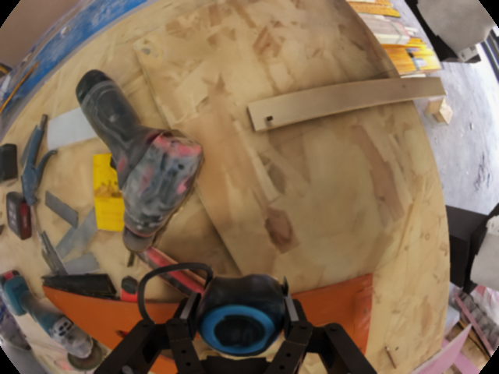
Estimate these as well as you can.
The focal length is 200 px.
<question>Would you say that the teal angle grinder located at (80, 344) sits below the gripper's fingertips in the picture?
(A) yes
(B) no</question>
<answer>(A)</answer>
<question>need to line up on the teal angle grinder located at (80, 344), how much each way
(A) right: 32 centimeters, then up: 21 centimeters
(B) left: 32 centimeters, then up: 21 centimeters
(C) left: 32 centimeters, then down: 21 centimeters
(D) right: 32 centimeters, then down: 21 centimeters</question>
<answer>(C)</answer>
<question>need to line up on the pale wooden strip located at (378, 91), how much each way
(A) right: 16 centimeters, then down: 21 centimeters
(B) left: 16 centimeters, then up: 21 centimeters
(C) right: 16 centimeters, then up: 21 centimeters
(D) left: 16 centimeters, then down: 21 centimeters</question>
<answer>(C)</answer>
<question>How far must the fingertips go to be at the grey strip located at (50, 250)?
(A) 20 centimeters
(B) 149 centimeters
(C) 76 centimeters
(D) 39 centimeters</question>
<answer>(D)</answer>
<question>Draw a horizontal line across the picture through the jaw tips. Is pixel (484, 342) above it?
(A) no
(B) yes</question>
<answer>(A)</answer>
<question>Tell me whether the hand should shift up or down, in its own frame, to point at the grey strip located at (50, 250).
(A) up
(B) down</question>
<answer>(B)</answer>
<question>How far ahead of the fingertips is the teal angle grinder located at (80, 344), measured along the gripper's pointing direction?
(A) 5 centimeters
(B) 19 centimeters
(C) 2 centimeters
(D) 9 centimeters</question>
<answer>(A)</answer>
